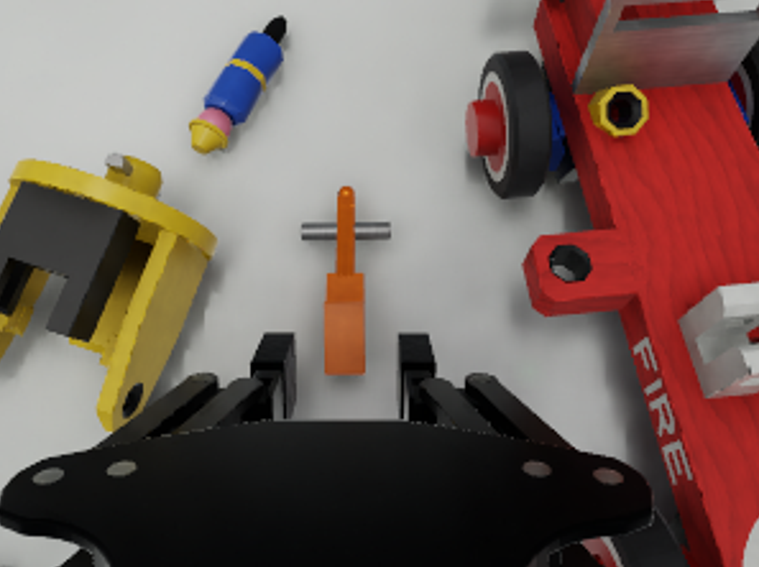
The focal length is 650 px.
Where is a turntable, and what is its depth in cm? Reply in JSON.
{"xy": [90, 236], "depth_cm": 16.4}
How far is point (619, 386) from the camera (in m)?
0.199
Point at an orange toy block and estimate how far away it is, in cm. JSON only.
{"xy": [348, 363], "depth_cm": 19.1}
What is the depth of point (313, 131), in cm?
24.5
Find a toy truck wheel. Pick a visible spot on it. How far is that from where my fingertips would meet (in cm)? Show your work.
Where the fingertips would meet: pixel (345, 369), depth ≈ 16.1 cm
Toy truck wheel: pixel (525, 128), depth ≈ 19.1 cm
Ahead = object depth - fingertip depth = 19.1 - 16.1 = 3.0 cm
Right of the fingertips ≈ 5.2 cm
Down from the fingertips ≈ -6.5 cm
Total distance = √(ahead² + right² + down²) = √(3.0² + 5.2² + (-6.5)²) = 8.8 cm
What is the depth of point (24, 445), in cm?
19.1
